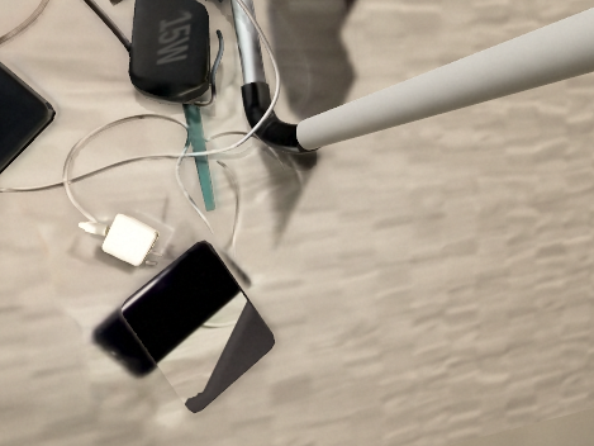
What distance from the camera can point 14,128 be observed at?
12.22 inches

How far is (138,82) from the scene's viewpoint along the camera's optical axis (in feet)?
1.03

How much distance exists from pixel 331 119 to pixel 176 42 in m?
0.17

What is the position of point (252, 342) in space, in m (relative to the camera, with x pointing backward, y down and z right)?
(-0.375, 0.137, -0.051)

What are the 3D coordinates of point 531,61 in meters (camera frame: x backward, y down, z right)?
(-0.179, -0.083, 0.121)

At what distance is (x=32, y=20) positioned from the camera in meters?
0.31

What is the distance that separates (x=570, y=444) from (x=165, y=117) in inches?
29.22

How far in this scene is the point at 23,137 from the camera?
0.31 metres

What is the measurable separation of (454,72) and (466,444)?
0.51m

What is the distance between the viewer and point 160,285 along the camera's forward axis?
0.35 meters

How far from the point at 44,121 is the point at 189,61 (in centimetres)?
14.8

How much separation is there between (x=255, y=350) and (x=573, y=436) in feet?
1.75

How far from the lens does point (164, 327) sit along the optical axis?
35.3cm

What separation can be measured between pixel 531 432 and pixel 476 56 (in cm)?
56.6

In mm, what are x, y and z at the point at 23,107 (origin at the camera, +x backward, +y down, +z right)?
(-310, -107, -256)

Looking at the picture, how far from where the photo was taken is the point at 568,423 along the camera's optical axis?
51.8 cm

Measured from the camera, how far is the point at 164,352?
35.4 cm

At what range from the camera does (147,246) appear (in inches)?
13.15
